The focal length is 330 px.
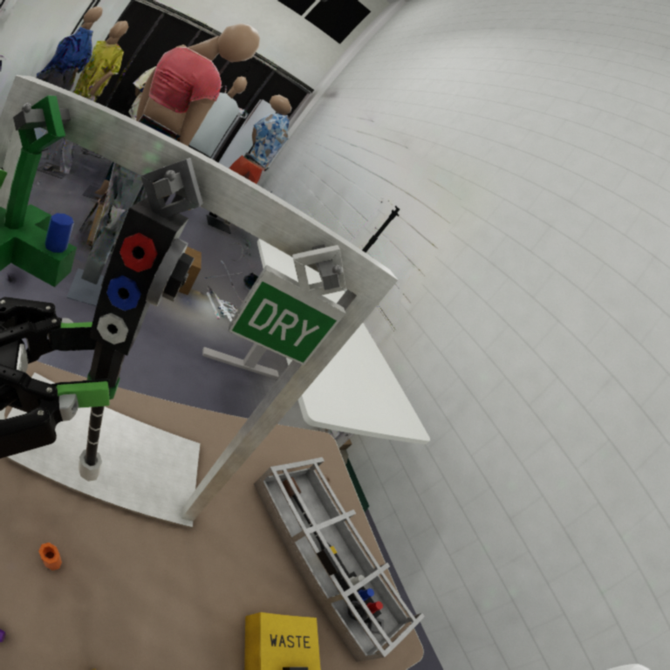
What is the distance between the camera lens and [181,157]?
169 millimetres

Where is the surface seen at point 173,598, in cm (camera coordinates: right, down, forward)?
(-22.3, 36.3, 31.1)

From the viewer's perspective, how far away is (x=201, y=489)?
0.380 metres

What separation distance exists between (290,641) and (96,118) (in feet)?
1.942

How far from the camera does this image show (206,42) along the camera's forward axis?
1121 mm

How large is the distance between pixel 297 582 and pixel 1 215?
0.615 m

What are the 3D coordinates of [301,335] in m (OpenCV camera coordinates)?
(-0.023, 0.000, 0.225)

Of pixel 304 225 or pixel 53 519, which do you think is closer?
pixel 304 225

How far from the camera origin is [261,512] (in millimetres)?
526

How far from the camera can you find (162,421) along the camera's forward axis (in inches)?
21.29

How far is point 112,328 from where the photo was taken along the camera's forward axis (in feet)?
0.620

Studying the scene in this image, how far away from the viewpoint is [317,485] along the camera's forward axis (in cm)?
63.5

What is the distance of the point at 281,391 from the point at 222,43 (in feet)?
5.997

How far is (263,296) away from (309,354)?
58 mm

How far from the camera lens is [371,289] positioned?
0.249m

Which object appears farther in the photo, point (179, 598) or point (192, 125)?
point (192, 125)

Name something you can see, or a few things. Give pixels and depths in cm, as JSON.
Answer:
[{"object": "grey container", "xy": [287, 513], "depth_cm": 55.2}, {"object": "green holder", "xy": [29, 232], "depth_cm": 14.3}, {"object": "sign", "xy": [278, 311], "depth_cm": 21.2}]
